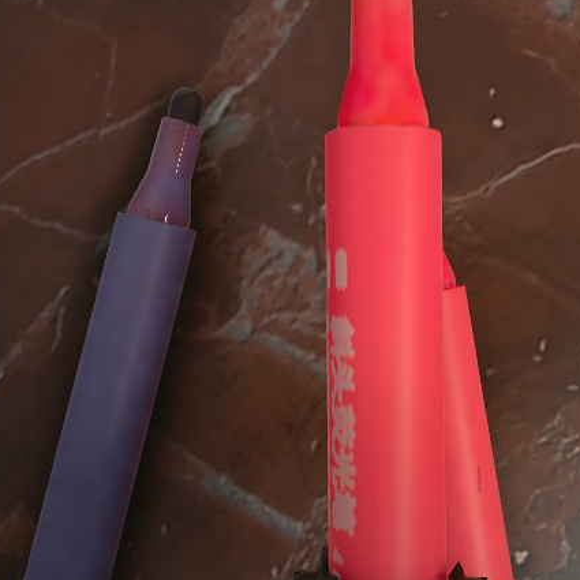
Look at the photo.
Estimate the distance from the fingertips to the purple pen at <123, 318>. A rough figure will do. approximately 7 cm
